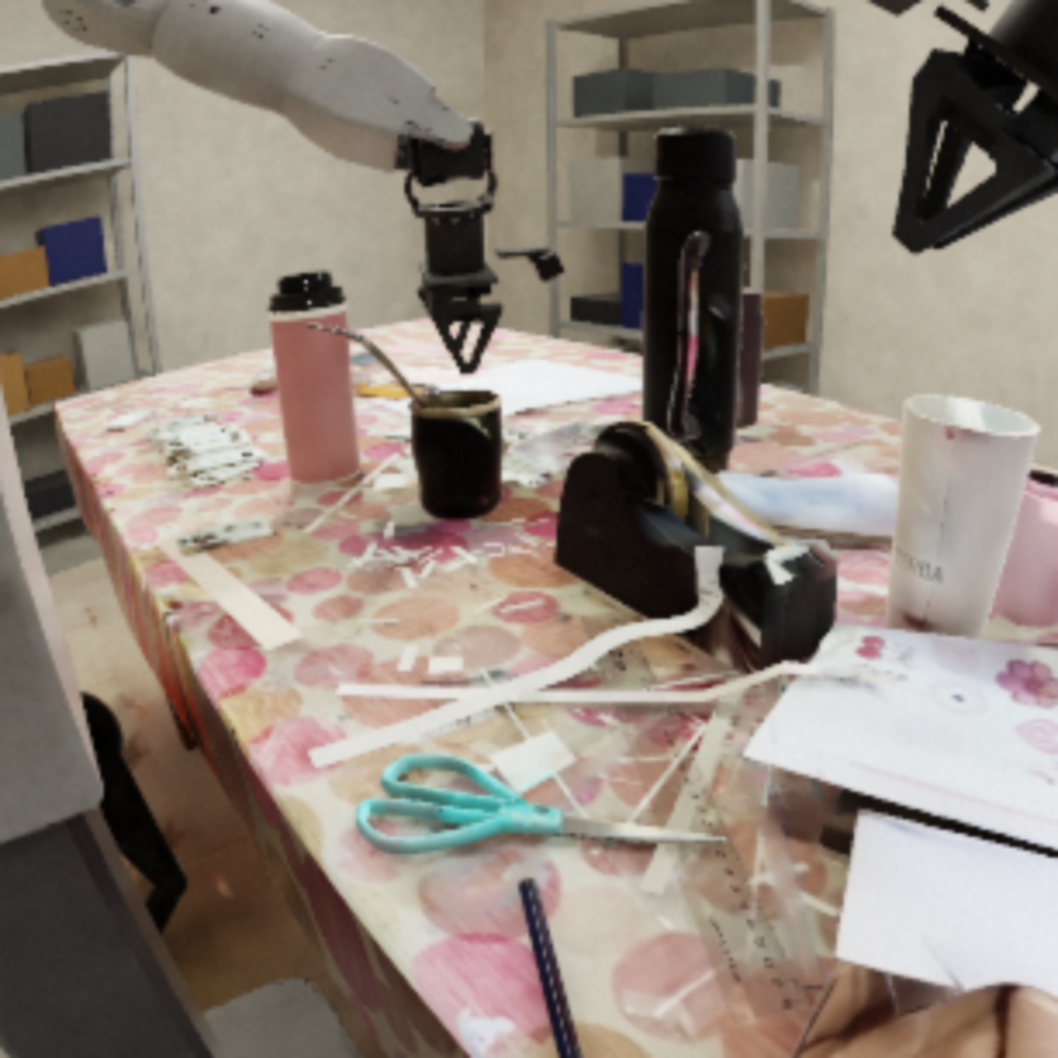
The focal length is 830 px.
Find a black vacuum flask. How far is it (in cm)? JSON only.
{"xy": [675, 236], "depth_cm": 64.9}
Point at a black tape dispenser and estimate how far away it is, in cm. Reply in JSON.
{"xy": [651, 509], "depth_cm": 51.7}
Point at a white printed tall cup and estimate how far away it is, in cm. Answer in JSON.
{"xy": [956, 537], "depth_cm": 45.3}
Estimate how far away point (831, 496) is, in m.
0.68
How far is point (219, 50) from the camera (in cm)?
55.7
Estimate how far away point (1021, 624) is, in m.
0.53
